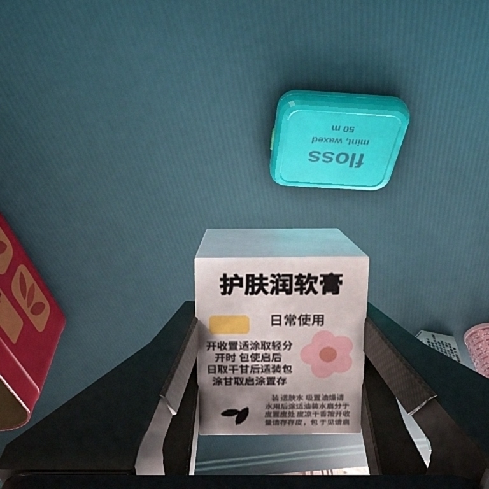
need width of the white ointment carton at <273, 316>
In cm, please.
4.4 centimeters
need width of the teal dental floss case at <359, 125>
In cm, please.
5.2 centimeters
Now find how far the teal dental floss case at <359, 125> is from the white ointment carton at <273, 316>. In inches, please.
3.9 inches
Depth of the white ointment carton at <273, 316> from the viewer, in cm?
13.2 centimeters
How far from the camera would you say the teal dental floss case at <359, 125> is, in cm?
19.6 centimeters
